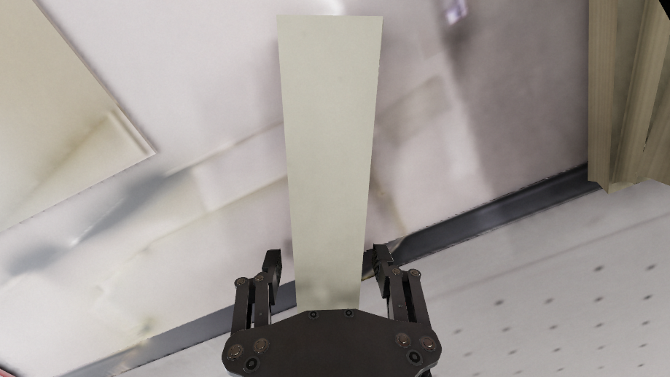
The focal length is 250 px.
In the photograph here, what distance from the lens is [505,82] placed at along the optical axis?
5.61 inches

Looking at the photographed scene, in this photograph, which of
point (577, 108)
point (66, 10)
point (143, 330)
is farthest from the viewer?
point (143, 330)

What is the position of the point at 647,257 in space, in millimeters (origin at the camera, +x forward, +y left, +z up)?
(206, -245, -54)

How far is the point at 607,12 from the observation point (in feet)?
0.40

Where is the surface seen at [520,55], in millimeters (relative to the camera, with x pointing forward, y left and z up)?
(137, -98, 70)

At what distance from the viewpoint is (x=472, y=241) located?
0.19 m

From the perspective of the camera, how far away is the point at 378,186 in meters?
0.17

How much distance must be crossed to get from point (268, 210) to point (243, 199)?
18 millimetres

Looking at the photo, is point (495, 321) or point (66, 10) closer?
point (66, 10)

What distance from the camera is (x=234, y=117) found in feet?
0.46

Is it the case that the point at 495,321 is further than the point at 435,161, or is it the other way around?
the point at 495,321

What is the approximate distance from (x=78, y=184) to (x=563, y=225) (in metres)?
0.32

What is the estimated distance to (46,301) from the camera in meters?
0.19

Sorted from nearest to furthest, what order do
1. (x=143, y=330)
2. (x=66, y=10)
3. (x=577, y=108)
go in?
(x=66, y=10) < (x=577, y=108) < (x=143, y=330)

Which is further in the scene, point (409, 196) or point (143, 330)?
point (143, 330)

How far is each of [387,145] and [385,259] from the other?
6.9 cm

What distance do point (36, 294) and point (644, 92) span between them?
1.303 feet

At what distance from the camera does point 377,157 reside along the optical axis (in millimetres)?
156

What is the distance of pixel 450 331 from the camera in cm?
23.2

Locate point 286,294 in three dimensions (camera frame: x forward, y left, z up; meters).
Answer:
(0.202, 0.038, -0.084)

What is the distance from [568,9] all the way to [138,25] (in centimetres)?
20.9

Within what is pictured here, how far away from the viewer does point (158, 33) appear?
0.12 metres

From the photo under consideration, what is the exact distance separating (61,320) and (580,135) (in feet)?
1.30
